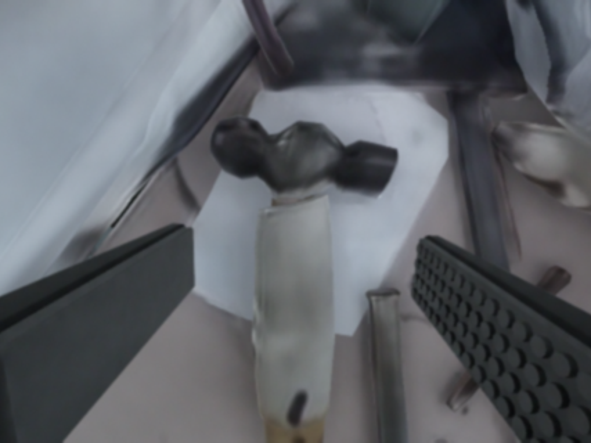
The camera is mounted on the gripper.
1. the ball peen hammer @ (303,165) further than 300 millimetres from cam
no
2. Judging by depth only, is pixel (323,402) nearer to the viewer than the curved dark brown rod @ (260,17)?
no
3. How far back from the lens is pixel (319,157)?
approx. 135 millimetres
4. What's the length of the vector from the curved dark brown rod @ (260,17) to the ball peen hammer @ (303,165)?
approx. 59 millimetres
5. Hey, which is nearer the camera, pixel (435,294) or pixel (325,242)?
pixel (435,294)
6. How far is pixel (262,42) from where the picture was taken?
approx. 124 millimetres
